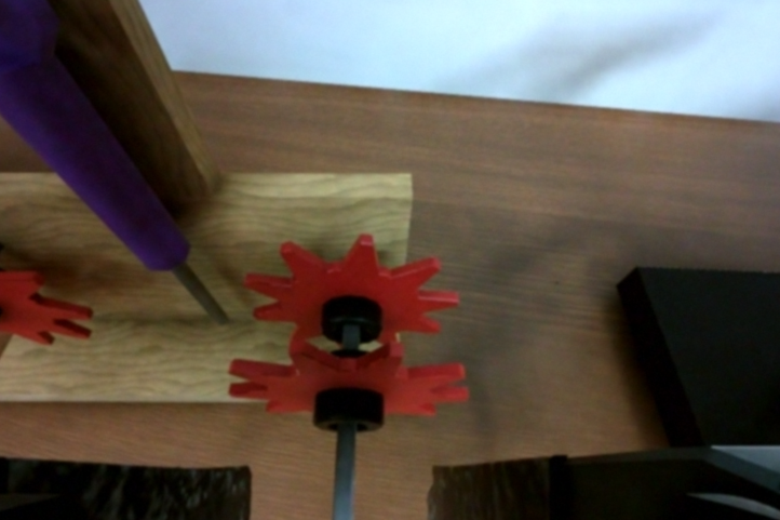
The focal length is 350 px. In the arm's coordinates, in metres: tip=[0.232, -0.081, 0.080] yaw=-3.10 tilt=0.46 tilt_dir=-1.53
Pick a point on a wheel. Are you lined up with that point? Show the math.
Wheel: at (333, 375)
Where the gripper would land: (348, 494)
Gap right in the picture ≈ -0.005 m
Gap up in the picture ≈ 0.030 m
Picture right, in the arm's axes = (cos(yaw), sin(yaw)) = (cos(-3.10), sin(-3.10)) = (-0.999, -0.042)
Picture up, in the arm's axes = (-sin(yaw), cos(yaw)) = (0.042, -0.999)
Move = gap right * picture right + gap up * picture up = -0.005 * (-0.999, -0.042) + 0.030 * (0.042, -0.999) = (0.006, -0.030) m
New position = tip + move = (0.232, -0.081) + (0.006, -0.030) = (0.238, -0.111) m
Length of the move = sqrt(0.006^2 + (-0.030)^2) = 0.031 m
Lined up (within 0.02 m)? 0.031 >= 0.02, so no
